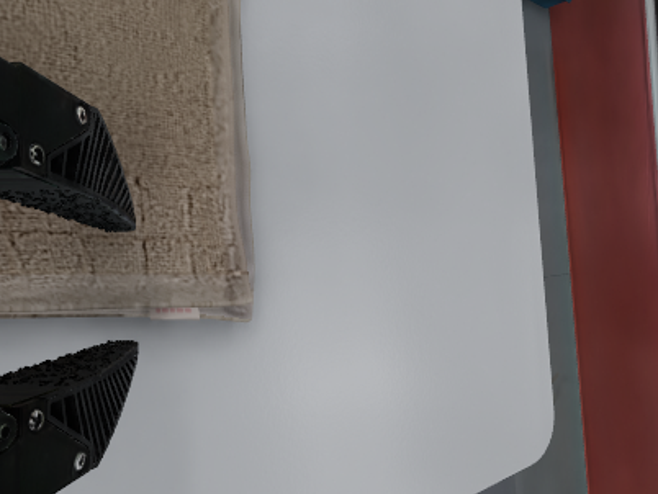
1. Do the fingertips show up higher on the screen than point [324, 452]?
yes
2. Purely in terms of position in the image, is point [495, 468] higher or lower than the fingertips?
lower
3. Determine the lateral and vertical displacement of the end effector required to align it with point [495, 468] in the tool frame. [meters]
0.195 m to the right and 0.148 m down
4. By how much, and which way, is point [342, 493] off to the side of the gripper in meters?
0.076 m to the right
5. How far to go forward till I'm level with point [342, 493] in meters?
0.148 m
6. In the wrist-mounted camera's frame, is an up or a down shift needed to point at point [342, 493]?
down
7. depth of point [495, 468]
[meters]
0.424 m
